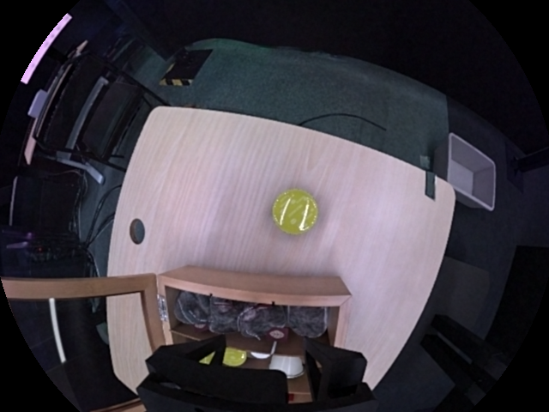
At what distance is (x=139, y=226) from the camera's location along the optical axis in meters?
1.018

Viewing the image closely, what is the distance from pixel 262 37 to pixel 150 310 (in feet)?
3.807

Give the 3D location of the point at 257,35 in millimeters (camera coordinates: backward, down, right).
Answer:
(-744, -889, -87)

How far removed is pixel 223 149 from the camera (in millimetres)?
286

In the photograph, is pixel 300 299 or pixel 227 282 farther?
pixel 227 282

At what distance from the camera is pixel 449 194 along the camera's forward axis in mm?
224

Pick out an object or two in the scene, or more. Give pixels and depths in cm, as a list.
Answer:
- black folding chair (103, 139): 65.2 cm
- green topped capsule (286, 213): 22.3 cm
- crate (465, 164): 71.4 cm
- grey mesh tea bag (263, 323): 19.7 cm

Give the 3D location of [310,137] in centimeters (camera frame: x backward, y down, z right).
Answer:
(-26.6, -9.8, 5.2)

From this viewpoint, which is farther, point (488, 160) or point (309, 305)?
point (488, 160)

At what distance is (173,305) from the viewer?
0.215 metres

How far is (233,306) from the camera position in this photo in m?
0.195

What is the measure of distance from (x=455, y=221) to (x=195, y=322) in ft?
3.970

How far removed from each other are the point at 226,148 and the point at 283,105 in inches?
31.33

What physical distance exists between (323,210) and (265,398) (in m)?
0.228

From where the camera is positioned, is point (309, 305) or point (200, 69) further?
point (200, 69)

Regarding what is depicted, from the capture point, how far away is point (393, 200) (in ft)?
0.790

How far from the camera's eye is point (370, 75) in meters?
0.876

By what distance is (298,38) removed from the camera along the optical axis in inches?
28.51
